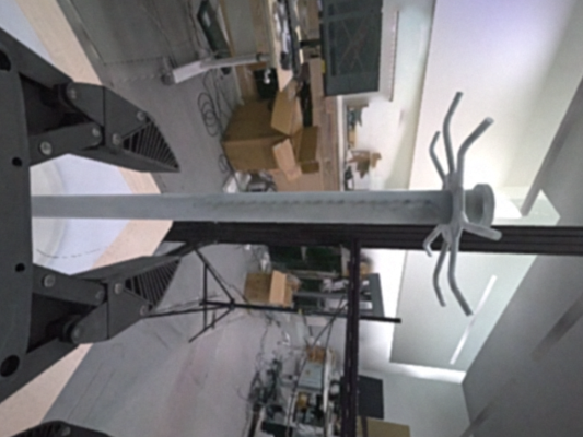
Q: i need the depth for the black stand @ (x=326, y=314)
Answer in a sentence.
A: The distance between the lens and the black stand @ (x=326, y=314) is 141.4 cm.
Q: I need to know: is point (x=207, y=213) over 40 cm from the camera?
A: Nope.
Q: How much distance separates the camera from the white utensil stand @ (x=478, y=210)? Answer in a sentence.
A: From the lens, the white utensil stand @ (x=478, y=210) is about 15.2 cm away.
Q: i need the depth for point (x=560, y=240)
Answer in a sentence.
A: The estimated depth of point (x=560, y=240) from the camera is 108.6 cm.
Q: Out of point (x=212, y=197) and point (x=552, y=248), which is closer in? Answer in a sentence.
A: When point (x=212, y=197) and point (x=552, y=248) are compared by distance to the camera, the closer is point (x=212, y=197).
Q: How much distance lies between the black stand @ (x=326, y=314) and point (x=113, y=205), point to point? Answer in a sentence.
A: The direct distance between the black stand @ (x=326, y=314) and point (x=113, y=205) works out to 132.9 cm.
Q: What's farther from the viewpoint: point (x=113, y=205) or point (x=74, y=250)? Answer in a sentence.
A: Given point (x=113, y=205) and point (x=74, y=250), the farther one from the lens is point (x=74, y=250).
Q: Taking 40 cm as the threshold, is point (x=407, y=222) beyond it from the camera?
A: Nope.
